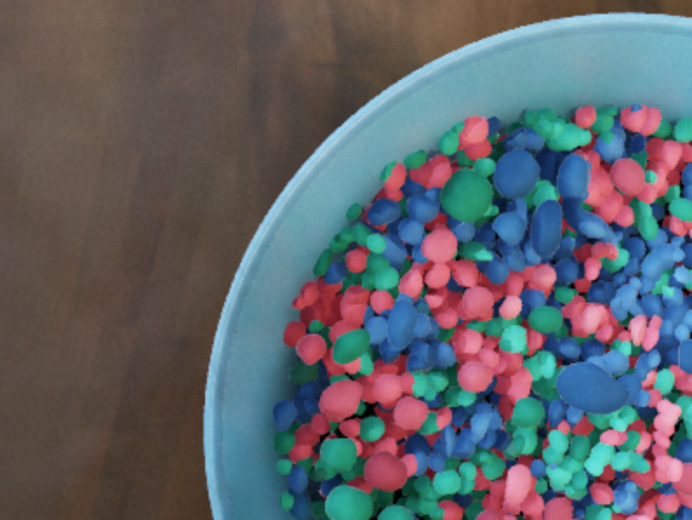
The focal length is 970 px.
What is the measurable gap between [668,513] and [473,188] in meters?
0.10

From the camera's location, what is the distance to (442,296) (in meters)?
0.22

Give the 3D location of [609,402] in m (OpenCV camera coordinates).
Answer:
(0.061, 0.033, 0.218)

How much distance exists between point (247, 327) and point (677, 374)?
0.333 feet

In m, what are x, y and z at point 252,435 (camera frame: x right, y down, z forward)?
(-0.020, 0.039, 0.216)

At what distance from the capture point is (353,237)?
8.69 inches

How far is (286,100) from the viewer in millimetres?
272

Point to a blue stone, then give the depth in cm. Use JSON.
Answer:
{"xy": [548, 225], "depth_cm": 21.4}

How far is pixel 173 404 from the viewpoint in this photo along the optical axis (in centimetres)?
28.0

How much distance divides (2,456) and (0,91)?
102 millimetres

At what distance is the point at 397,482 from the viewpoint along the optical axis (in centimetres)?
21.9

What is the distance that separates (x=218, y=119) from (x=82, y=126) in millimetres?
37

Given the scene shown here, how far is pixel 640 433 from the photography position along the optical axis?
0.23 metres

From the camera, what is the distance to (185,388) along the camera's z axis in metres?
0.28

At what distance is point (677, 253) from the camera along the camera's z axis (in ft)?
0.73
